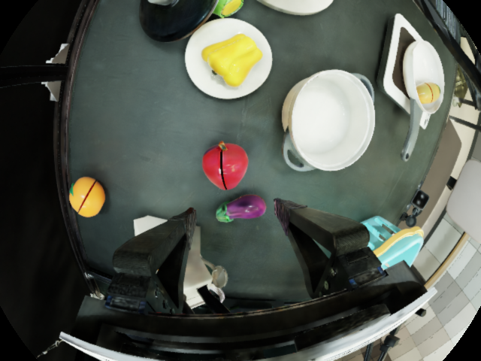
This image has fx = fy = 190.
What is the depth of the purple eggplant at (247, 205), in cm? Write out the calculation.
True span ≈ 6.9 cm
Edge pixels: (216, 211), (265, 203)
Span in the image = √((265 - 216)² + (211 - 203)²) = 50 px
Depth = focal length · true span / span in the image = 190 · 6.9 / 50 = 26.2 cm
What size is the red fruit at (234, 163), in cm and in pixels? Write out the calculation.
True span ≈ 4.8 cm
Edge pixels: (232, 143), (237, 184)
Span in the image = √((237 - 232)² + (184 - 143)²) = 41 px
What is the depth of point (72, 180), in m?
0.23
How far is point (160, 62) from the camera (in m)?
0.18
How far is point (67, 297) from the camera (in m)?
0.22
